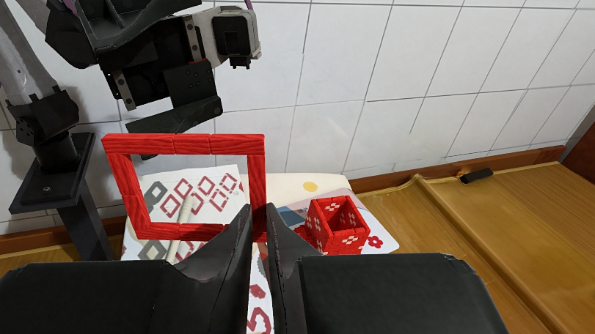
Q1. How much distance lies between the small red block near column 163, row 234 and pixel column 70, row 201, point to point? (Unit: millimetres)
A1. The distance is about 462 mm.

Q2. How much distance lies between pixel column 571, row 120 and pixel column 256, row 41, point to point? (Unit: millimetres)
A2. The distance is about 1600 mm.

Q3. How much distance lies between pixel column 53, row 110 and pixel column 237, row 48, point to point? (Unit: millimetres)
A3. The distance is about 365 mm.

